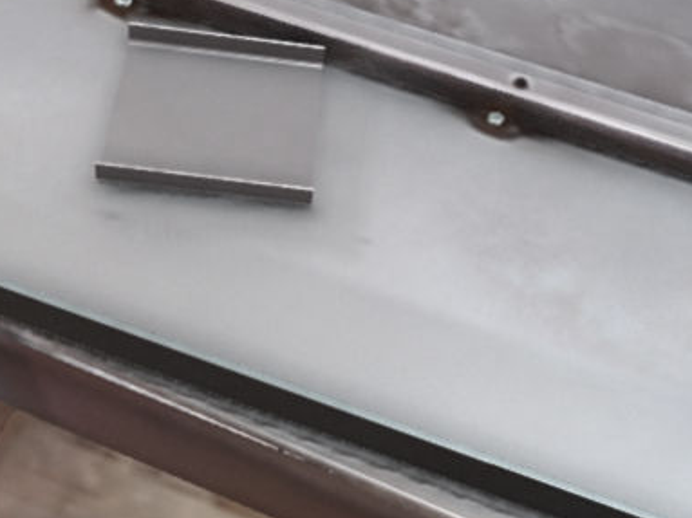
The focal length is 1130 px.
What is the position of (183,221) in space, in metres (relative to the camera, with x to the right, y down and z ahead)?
(-0.060, -0.014, 0.411)

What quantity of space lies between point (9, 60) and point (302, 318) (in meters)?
0.167

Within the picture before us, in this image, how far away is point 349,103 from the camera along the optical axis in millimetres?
460

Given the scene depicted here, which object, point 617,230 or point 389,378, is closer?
point 389,378

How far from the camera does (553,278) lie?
0.419 metres

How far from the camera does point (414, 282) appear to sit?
409 millimetres

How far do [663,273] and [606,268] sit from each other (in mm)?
22

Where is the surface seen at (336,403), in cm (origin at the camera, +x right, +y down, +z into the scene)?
(-0.3, 4.5, 35.3)

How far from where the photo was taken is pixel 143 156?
42.6 cm

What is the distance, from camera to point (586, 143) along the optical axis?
0.463 metres

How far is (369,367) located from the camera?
1.260 feet

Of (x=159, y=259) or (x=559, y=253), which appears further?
(x=559, y=253)

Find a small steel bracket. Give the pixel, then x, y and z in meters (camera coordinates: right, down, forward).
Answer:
[192, 82], at (-0.062, -0.071, 0.453)

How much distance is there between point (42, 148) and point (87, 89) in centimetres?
3.6

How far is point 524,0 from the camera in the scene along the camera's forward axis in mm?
522

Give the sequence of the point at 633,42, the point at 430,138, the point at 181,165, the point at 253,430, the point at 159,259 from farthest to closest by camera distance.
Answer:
the point at 633,42 > the point at 430,138 > the point at 181,165 > the point at 159,259 > the point at 253,430

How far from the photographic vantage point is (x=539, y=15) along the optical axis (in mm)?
517

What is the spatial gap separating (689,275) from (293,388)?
0.167m
